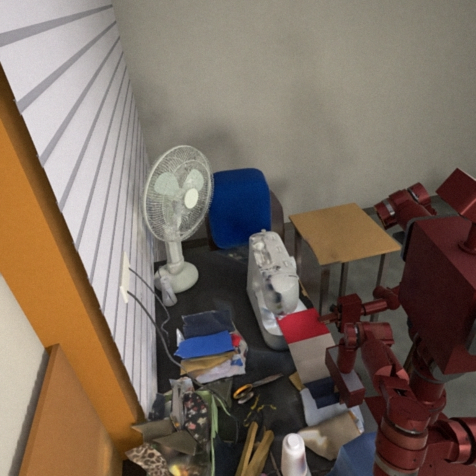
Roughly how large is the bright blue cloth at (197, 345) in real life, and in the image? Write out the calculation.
Physical size ≈ 17.4 cm
Edge pixels: (178, 348), (231, 340)
Size in the image = √((231 − 178)² + (348 − 340)²) = 54 px
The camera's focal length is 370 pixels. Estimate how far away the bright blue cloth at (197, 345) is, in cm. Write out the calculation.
Distance from the camera = focal length × physical size / size in the image = 370 × 17.4 / 54 = 119.2 cm
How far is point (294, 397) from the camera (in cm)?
119.0
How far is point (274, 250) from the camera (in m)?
1.36
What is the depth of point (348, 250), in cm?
183.3
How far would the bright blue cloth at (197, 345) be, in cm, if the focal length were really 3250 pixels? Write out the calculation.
Distance from the camera = focal length × physical size / size in the image = 3250 × 17.4 / 54 = 1047.2 cm
